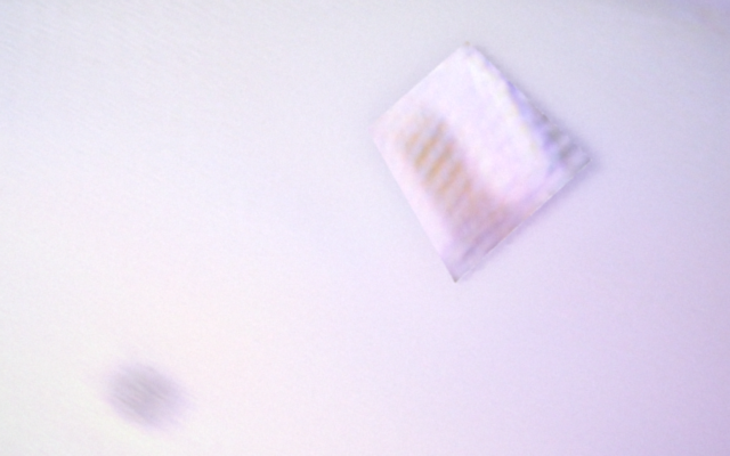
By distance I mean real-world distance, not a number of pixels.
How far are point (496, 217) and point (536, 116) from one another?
0.094 ft

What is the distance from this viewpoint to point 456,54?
2.441 feet

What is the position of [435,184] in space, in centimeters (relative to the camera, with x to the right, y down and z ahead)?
(1.9, -1.2, 74.0)

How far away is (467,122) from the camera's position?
741mm

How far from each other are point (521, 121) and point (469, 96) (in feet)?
0.057

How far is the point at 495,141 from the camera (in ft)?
2.415

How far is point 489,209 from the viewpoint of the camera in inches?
28.86

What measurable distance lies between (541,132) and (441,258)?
0.043 m

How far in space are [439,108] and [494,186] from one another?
27 millimetres

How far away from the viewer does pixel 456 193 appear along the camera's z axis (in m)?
0.738

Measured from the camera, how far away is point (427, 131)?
0.744 meters

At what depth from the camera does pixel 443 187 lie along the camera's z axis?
0.740m

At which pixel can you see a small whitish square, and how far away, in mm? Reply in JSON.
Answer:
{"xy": [461, 194], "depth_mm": 737}

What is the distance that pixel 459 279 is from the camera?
2.406 feet

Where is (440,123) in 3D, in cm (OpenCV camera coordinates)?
(2.0, -2.8, 74.3)
